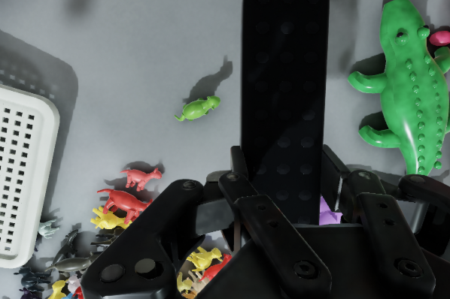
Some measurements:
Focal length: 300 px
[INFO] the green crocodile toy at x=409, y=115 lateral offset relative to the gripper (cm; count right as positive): +14
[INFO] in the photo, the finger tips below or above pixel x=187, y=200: above
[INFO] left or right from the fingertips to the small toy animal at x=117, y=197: left
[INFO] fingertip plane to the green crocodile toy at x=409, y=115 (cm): 10
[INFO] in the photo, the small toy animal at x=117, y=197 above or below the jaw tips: below
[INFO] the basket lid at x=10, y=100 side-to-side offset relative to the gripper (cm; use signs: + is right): -22
